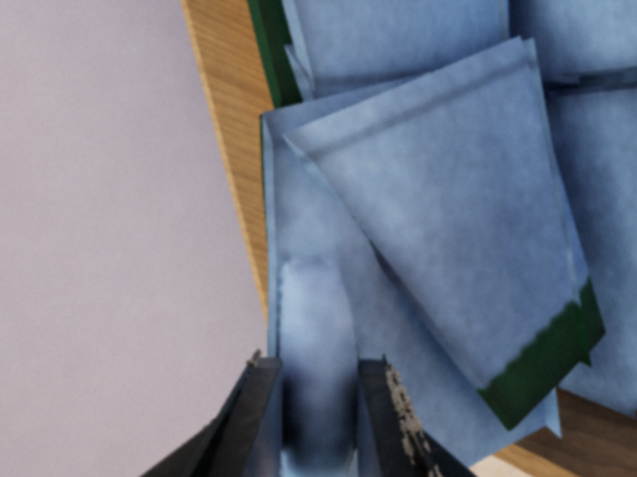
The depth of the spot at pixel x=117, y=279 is 43.9 cm.
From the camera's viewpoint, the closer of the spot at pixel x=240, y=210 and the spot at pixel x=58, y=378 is the spot at pixel x=240, y=210.
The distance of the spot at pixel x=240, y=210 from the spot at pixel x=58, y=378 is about 14.7 cm.
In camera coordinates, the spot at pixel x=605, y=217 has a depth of 19.6 cm.
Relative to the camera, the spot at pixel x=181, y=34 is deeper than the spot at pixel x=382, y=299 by 31.5 cm.
